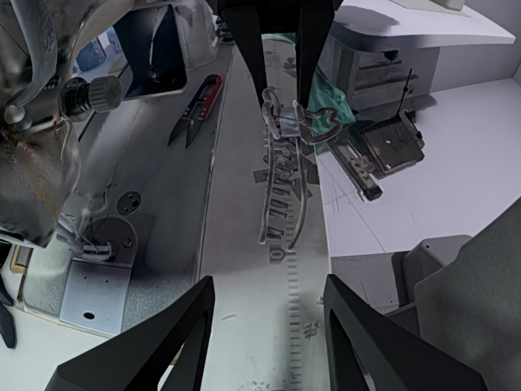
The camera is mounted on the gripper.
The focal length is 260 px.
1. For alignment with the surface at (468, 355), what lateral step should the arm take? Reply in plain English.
The off-center distance of the surface at (468, 355) from the gripper centerline is 8.9 inches right.
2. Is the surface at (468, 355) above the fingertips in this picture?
No.
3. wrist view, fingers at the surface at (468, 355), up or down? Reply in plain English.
To line up on the surface at (468, 355), the camera view shows the gripper should go down.
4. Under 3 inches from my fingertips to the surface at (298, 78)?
no
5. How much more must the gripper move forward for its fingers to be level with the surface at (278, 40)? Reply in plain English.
In the gripper's forward direction, the gap from the tips to the surface at (278, 40) measures 14.2 inches.
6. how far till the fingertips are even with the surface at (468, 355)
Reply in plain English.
The axial distance from the jaws to the surface at (468, 355) is 1.0 inches.
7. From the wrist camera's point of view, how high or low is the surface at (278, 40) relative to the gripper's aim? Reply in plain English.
On the wrist cam picture, the surface at (278, 40) is away from where the fingers aim, vertically, by 5.8 inches up.
